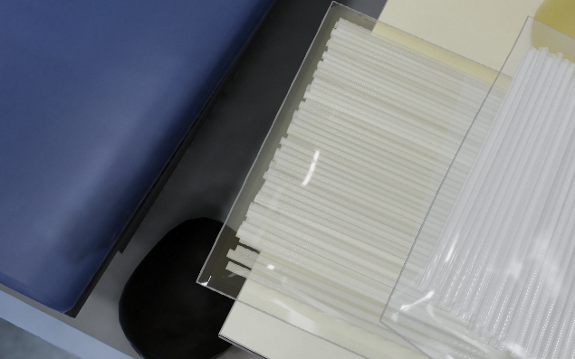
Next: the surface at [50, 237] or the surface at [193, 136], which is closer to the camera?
the surface at [50, 237]
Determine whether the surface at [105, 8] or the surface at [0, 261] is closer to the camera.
the surface at [0, 261]
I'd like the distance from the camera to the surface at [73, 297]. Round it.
68 cm
